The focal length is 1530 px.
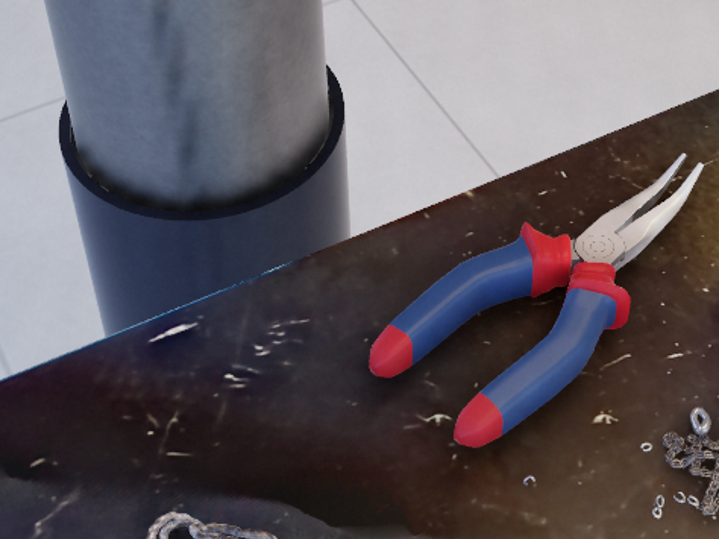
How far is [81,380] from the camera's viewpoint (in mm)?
585

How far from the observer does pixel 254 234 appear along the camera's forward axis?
2.980 ft

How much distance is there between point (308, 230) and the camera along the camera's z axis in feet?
3.08

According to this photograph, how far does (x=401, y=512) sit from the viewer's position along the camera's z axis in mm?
544

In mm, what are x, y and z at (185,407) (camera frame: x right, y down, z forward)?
(-65, 51, 575)

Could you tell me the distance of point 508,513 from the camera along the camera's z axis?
54.2 centimetres

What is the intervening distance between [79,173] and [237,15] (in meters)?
0.18

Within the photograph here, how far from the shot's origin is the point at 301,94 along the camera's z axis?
875 mm

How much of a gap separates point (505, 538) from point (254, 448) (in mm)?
96

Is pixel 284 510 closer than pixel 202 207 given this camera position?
Yes

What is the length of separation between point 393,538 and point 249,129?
37.2 cm

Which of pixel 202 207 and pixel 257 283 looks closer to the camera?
pixel 257 283

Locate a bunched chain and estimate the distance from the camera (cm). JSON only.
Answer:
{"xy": [678, 442], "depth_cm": 55.7}

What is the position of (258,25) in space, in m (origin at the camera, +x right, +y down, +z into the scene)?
(-0.054, -0.130, 0.810)

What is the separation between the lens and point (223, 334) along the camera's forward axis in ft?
1.96

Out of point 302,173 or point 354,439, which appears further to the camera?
point 302,173

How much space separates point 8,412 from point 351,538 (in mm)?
140

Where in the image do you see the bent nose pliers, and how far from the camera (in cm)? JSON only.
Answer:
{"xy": [511, 389], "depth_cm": 54.7}

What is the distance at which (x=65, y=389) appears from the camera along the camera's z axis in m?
0.58
